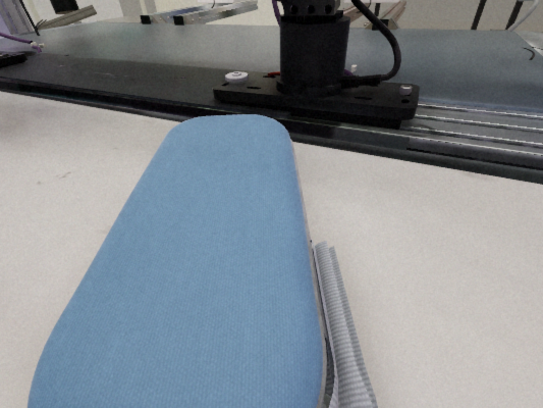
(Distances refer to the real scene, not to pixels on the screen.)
Prompt: How much distance lies between pixel x=318, y=363 and pixel x=139, y=293, point to point?
Response: ~5.2 centimeters.

Prompt: How far apart, point to point, are pixel x=236, y=366 and pixel x=117, y=269?
Response: ~4.8 centimeters.

Prompt: Checking: how far is pixel x=139, y=293 from my camera right now?
Response: ~8.1 centimeters.

Prompt: Is pixel x=58, y=85 set back farther from the camera than pixel x=249, y=119? True or false?
Response: True.

Prompt: At what distance from the camera does pixel x=117, y=269 appear?
Response: ~8.8 centimeters.

Prompt: Is pixel x=415, y=218 nearer to the point the photo was taken from than pixel x=318, y=363? True or false?
Response: False.

Prompt: How far is it from pixel x=249, y=119 over to pixel x=58, y=85?
Response: ~35.8 centimeters.

Prompt: Tell me if pixel x=236, y=366 is nearer to the camera than 10 centimeters. True or false?
Response: True.

